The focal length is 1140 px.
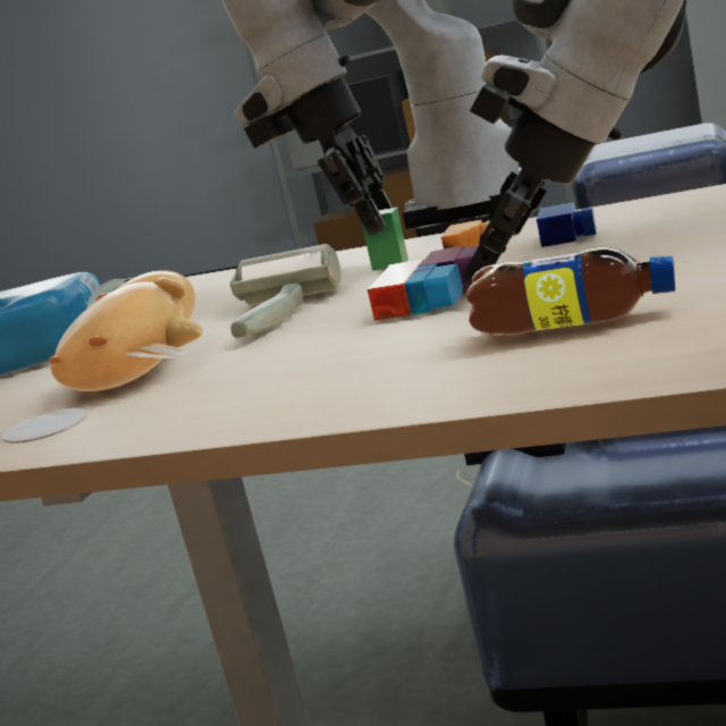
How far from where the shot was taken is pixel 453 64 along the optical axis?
1.473m

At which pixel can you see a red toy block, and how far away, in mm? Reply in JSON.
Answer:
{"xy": [386, 298], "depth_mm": 1067}

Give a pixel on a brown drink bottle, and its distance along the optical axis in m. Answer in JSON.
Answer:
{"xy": [606, 280], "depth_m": 0.871}

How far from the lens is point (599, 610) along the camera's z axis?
1.422 m

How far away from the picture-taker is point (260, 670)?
126.4 centimetres

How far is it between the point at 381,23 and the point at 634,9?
581 mm

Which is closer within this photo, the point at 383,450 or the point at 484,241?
the point at 383,450

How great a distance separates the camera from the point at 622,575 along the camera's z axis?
4.587ft

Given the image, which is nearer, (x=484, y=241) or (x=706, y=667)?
(x=484, y=241)

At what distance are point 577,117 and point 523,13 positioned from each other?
0.413 feet

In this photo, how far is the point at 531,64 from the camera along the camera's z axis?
104.4cm

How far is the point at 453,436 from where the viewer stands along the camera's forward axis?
77.1cm

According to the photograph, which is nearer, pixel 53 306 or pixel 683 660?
pixel 53 306

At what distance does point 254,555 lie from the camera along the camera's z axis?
50.55 inches

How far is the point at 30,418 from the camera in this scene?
40.58 inches

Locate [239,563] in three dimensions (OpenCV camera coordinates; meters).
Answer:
(-0.135, 0.220, 1.245)

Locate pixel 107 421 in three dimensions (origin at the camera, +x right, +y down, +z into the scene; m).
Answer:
(-0.217, 0.049, 0.961)

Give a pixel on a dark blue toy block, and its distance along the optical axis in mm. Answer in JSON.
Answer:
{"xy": [562, 220], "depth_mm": 1211}

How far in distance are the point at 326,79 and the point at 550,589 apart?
68.2cm

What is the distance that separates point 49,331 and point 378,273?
368mm
